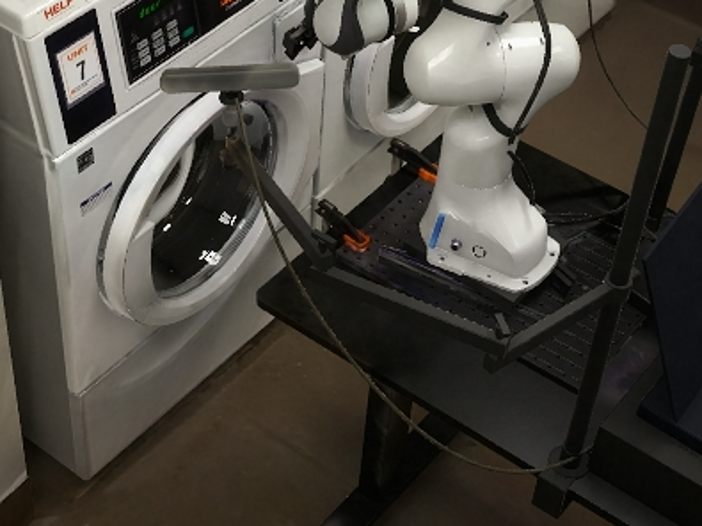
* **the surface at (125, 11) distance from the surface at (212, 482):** 3.5 ft
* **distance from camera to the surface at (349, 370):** 10.6 ft
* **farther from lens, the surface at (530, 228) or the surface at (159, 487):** the surface at (159, 487)
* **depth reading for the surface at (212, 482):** 9.9 ft
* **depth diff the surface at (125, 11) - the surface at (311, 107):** -1.7 ft
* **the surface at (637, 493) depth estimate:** 6.9 ft
